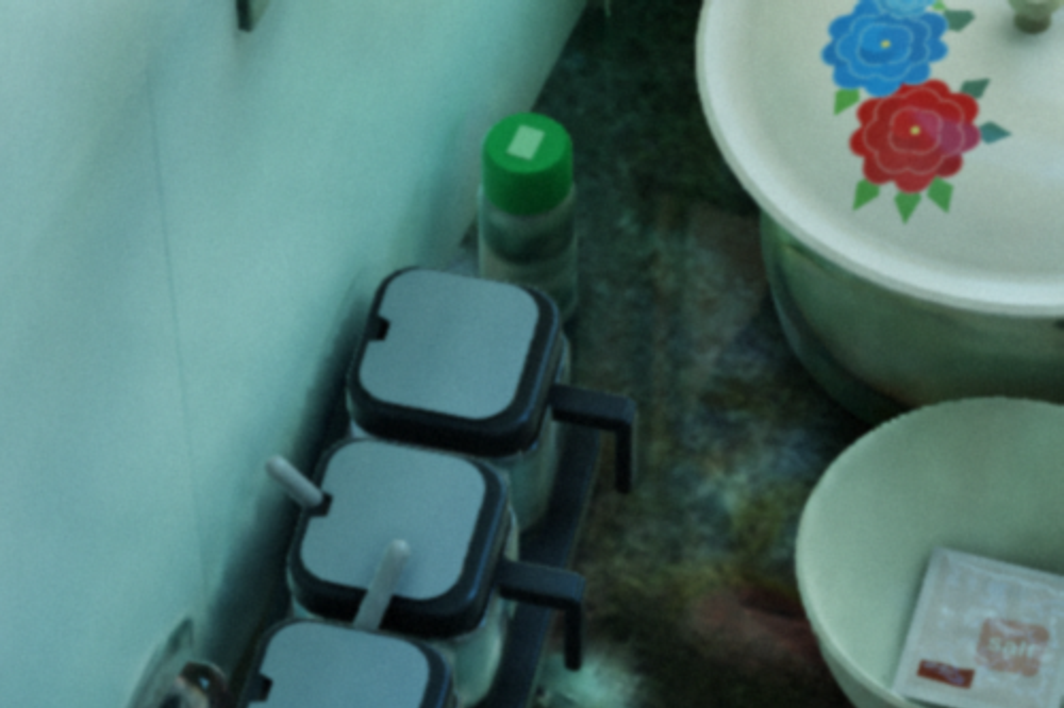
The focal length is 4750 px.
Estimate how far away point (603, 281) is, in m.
2.023
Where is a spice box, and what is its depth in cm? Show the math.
Pixel: (437, 396)
Opposite edges: (368, 310), (631, 487)
Size in the image = sqrt((631 - 368)**2 + (487 - 310)**2) = 317 px
Actual size ~ 12.8 cm
Distance = focal length * actual size / size in the image = 4750 * 12.8 / 317 = 191.8 cm
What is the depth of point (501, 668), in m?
1.877
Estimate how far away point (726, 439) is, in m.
1.970
